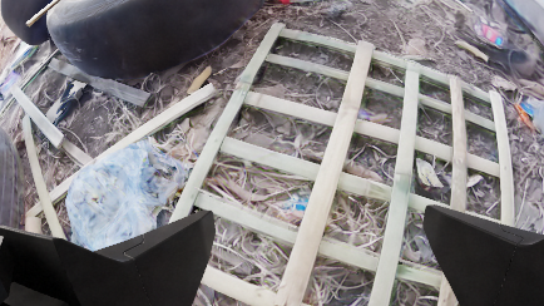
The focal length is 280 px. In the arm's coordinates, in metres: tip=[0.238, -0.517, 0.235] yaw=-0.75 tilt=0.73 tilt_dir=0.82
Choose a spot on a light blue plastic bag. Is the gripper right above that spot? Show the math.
Light blue plastic bag: pixel (115, 211)
Going straight down, the gripper lands at: (308, 272)
Offset right in the picture ~ -0.309 m
Offset up in the picture ~ 0.082 m
Picture right, in the arm's axes = (cos(yaw), sin(yaw)) = (cos(-0.75), sin(-0.75)) = (0.732, -0.682)
Picture up, in the arm's axes = (-sin(yaw), cos(yaw)) = (0.682, 0.732)
Move = offset right * picture right + offset up * picture up = -0.309 * (0.732, -0.682) + 0.082 * (0.682, 0.732) = (-0.170, 0.271) m
New position = tip + move = (0.238, -0.517) + (-0.170, 0.271) = (0.068, -0.246) m
Length of the move = sqrt((-0.170)**2 + 0.271**2) = 0.320 m
Lined up (within 0.02 m)? 0.320 >= 0.02, so no
